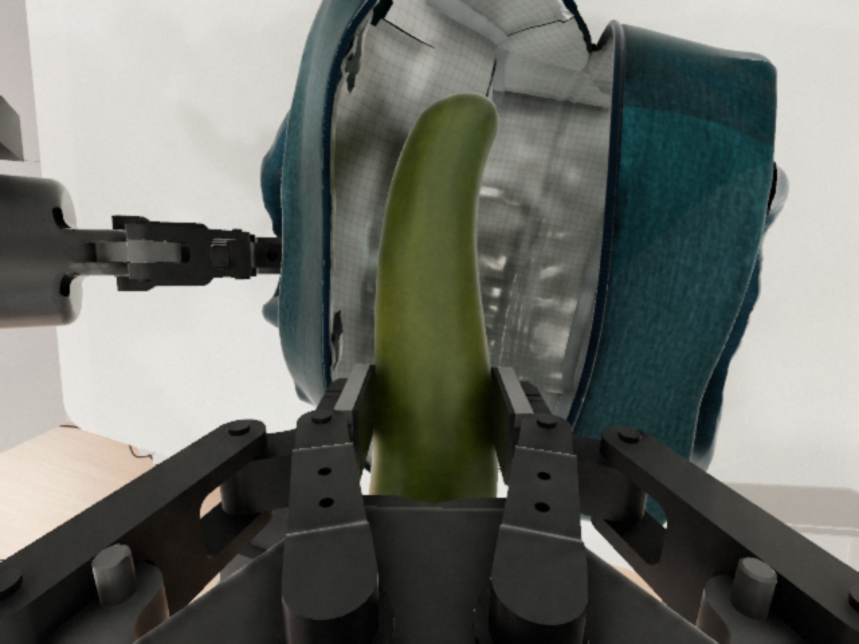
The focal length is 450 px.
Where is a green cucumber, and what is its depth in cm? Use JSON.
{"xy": [412, 392], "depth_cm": 13.9}
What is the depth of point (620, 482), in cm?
10.4
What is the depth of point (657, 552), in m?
0.098
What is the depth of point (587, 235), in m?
0.313
